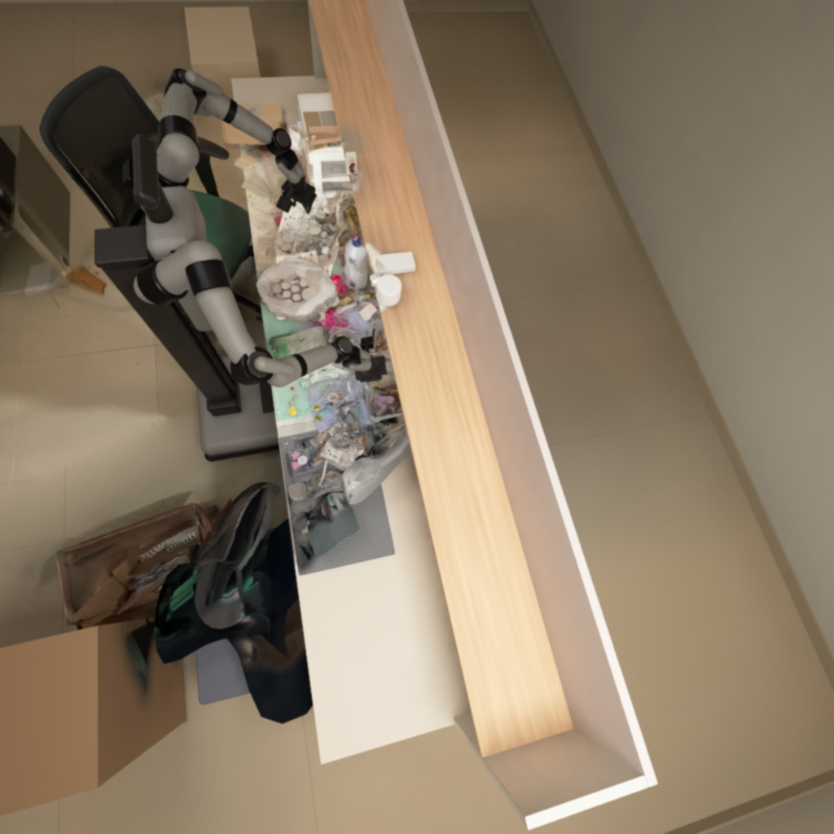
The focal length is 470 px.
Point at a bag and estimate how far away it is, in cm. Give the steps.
Pixel: (297, 217)
Edge pixels: (281, 220), (339, 235)
Span in the image = sqrt((339 - 281)**2 + (235 - 220)**2) = 60 px
True span ~ 23.0 cm
Distance = focal length * true span / span in the image = 470 * 23.0 / 60 = 180.2 cm
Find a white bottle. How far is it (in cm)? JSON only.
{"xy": [356, 261], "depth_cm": 161.3}
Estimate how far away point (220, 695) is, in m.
1.557
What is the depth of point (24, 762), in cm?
122.7
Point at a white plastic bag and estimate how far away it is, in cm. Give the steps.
Pixel: (327, 295)
Edge pixels: (268, 306), (324, 271)
Span in the image = sqrt((324 - 268)**2 + (306 - 271)**2) = 66 px
True span ~ 23.9 cm
Distance = focal length * true span / span in the image = 470 * 23.9 / 66 = 170.2 cm
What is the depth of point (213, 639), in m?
1.490
